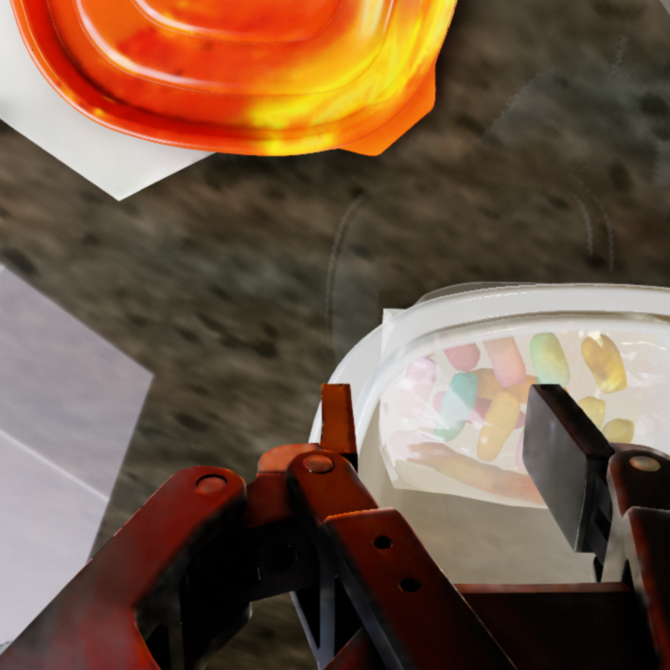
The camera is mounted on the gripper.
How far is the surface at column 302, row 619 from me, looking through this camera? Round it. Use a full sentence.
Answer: In this image, the depth of the surface at column 302, row 619 is roughly 5 inches.
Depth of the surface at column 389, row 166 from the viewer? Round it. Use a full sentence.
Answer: In this image, the depth of the surface at column 389, row 166 is roughly 11 inches.
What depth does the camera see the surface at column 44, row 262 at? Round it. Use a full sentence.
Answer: Measured from the camera, the surface at column 44, row 262 is 11 inches away.
